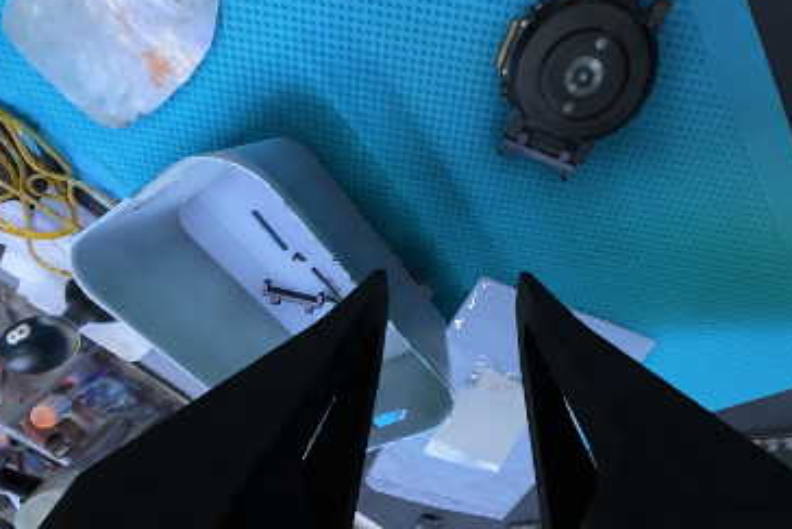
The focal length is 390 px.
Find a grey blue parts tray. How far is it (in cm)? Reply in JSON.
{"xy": [131, 260], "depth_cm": 14.7}
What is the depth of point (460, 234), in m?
0.164
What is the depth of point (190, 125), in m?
0.148
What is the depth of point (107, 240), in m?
0.136
